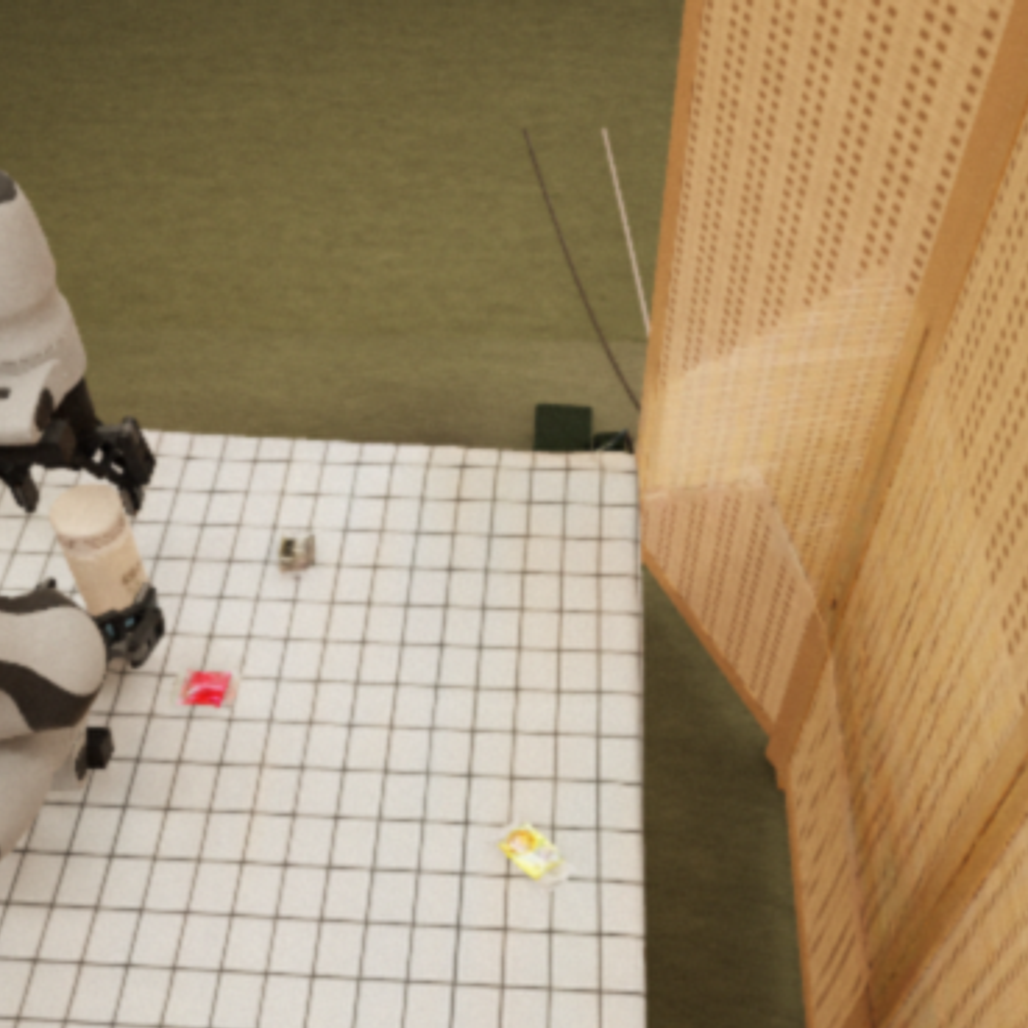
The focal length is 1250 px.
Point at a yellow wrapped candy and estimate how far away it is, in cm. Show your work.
Location: (553, 867)
Edges: (501, 828), (560, 882)
Size in pixels = sqrt((560 - 501)^2 + (882 - 828)^2) = 80 px
Actual size: about 7.0 cm
Distance from the camera = focal length * actual size / size in pixels = 1250 * 7.0 / 80 = 109.4 cm
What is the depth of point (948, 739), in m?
1.123
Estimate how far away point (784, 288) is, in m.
1.483
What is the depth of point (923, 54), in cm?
114.5
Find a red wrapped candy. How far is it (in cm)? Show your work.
Location: (210, 692)
Edges: (172, 685), (236, 691)
Size in pixels = sqrt((236 - 172)^2 + (691 - 685)^2) = 64 px
Actual size: about 6.2 cm
Distance from the camera = focal length * actual size / size in pixels = 1250 * 6.2 / 64 = 121.1 cm
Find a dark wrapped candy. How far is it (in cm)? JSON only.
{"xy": [302, 564], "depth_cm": 128.8}
